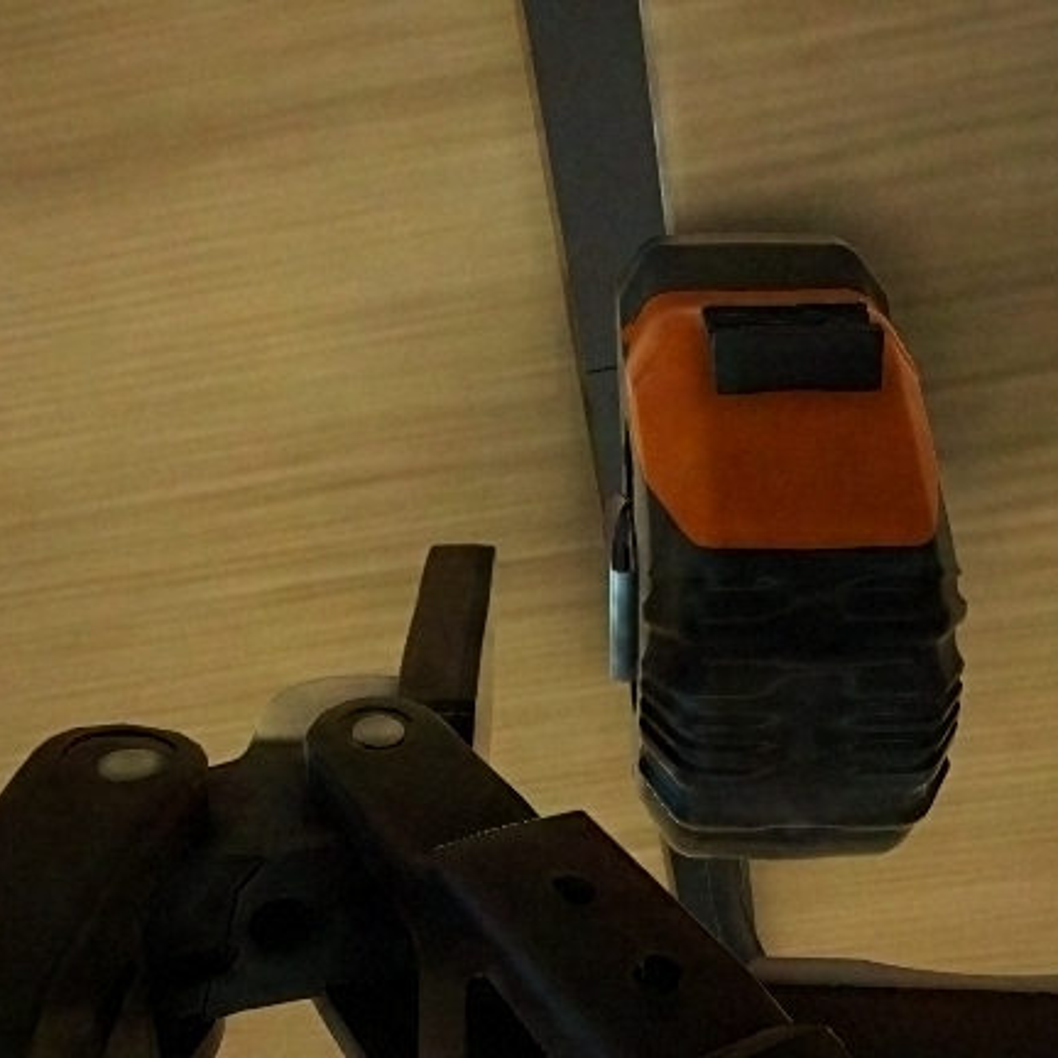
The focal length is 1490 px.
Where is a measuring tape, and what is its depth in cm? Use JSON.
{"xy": [794, 713], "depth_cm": 15.8}
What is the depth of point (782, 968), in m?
0.096
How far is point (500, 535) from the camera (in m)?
0.226
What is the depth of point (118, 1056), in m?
0.097
